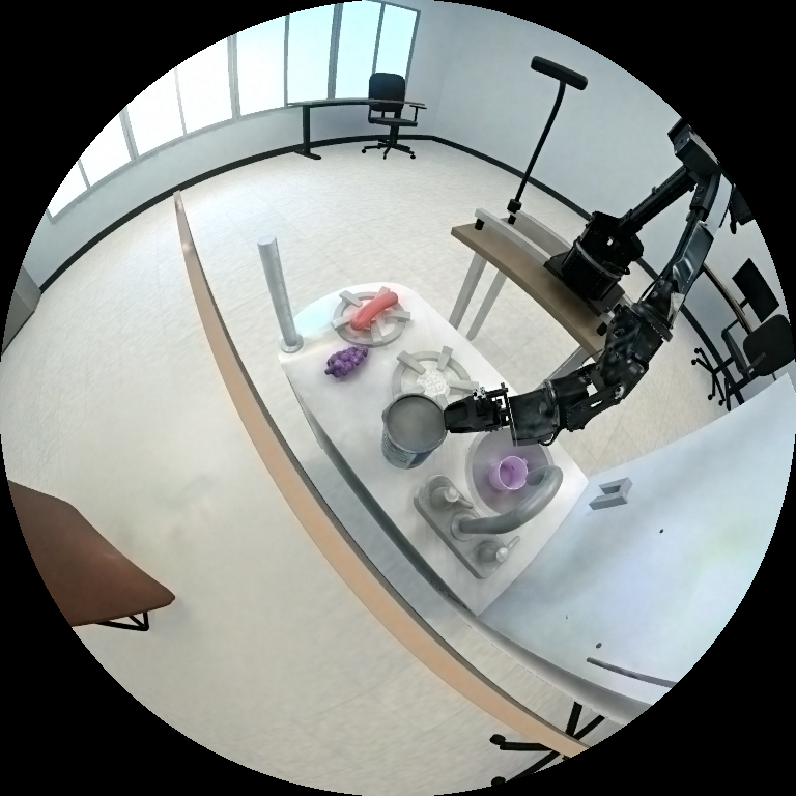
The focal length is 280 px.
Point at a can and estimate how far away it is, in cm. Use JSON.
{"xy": [419, 435], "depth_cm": 26.9}
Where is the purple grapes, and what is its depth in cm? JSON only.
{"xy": [337, 367], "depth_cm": 38.6}
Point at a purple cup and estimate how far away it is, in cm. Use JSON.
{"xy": [515, 477], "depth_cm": 41.5}
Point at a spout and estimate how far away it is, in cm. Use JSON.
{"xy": [539, 496], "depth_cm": 20.8}
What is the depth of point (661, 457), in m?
0.238
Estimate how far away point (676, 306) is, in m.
0.135
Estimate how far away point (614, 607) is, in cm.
13.1
